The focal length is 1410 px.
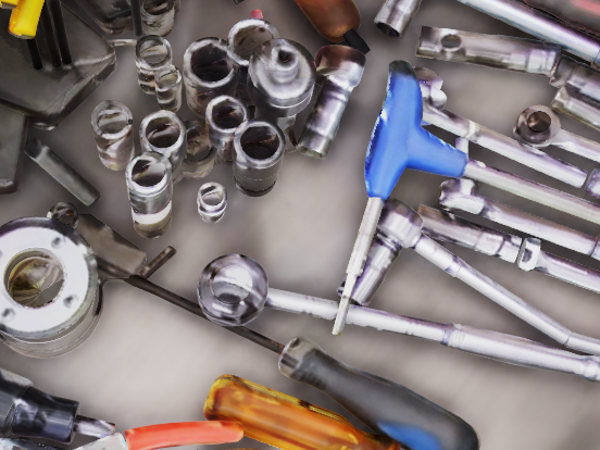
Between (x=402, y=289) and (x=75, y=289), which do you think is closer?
(x=75, y=289)

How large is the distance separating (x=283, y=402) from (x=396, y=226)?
0.124 m

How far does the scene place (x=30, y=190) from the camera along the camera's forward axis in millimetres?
859

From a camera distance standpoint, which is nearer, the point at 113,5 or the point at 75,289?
the point at 75,289

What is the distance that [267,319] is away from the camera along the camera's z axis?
0.845m

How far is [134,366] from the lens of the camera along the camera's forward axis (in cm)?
83.1

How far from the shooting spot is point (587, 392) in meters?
0.845

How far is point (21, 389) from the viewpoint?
0.788 meters

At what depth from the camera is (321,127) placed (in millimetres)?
851

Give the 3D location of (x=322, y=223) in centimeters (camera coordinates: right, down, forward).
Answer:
(1.4, -0.1, 86.5)

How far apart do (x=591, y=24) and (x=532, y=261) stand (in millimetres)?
163

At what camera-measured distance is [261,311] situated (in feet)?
2.721

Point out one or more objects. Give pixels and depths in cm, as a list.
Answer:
- metal ring [47, 263]: 82.3 cm

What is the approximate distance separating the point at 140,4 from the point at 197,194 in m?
0.120

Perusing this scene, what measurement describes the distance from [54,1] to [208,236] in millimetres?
173

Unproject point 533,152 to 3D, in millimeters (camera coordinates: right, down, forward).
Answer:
(143, -44, 864)

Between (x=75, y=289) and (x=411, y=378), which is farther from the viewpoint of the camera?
(x=411, y=378)

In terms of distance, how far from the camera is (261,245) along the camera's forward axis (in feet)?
2.816
